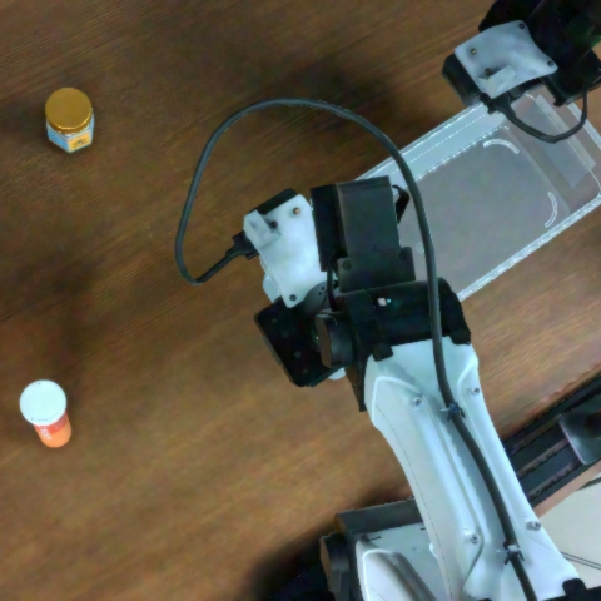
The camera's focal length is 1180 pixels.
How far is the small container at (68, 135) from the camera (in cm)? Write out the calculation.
Physical size ≈ 4.0 cm
Opposite edges: (49, 137), (92, 134)
Size in the image = √((92 − 49)² + (137 − 134)²) = 43 px
Distance = focal length × physical size ÷ size in the image = 1180 × 4.0 ÷ 43 = 109.8 cm
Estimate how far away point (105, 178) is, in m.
1.076
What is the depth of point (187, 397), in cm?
103.2
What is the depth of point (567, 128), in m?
1.061
